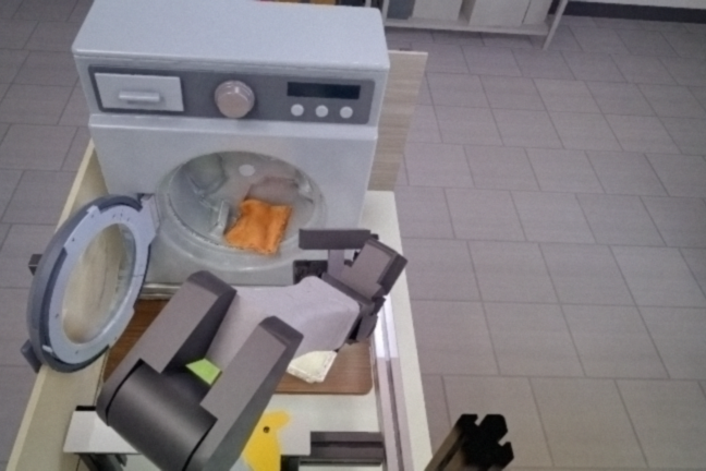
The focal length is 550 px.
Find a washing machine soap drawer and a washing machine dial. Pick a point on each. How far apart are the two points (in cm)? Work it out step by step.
Washing machine soap drawer: at (136, 88), depth: about 67.7 cm
Washing machine dial: at (241, 100), depth: about 67.6 cm
Gap across the image: about 12.9 cm
Depth gap = 67.7 - 67.6 = 0.1 cm
Total distance = sqrt(gap across the image^2 + depth gap^2) = sqrt(12.9^2 + 0.1^2) = 12.9 cm
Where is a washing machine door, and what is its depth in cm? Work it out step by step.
Position in the image: (101, 285)
Opposite edges: (58, 371), (117, 194)
Span in the image = sqrt((117 - 58)^2 + (371 - 194)^2) = 187 px
Physical span: about 23.9 cm
Depth = focal length * physical span / span in the image = 550 * 23.9 / 187 = 70.3 cm
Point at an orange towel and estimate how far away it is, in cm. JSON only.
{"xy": [253, 222], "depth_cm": 96.0}
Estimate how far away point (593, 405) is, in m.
1.86
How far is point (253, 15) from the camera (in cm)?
71.8
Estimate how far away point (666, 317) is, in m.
2.11
